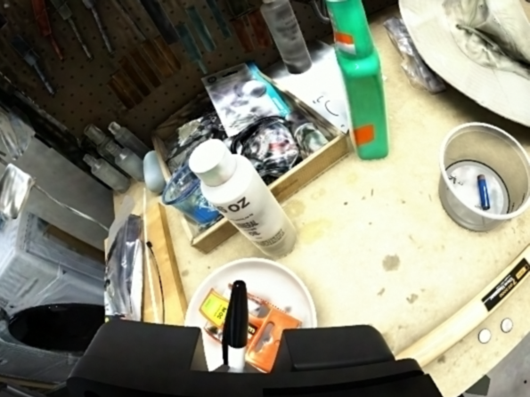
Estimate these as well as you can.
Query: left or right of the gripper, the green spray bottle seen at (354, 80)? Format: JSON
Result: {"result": "right"}
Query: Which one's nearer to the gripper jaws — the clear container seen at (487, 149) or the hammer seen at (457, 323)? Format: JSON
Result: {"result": "hammer"}
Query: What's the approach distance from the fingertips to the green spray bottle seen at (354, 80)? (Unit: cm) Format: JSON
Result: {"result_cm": 16.2}
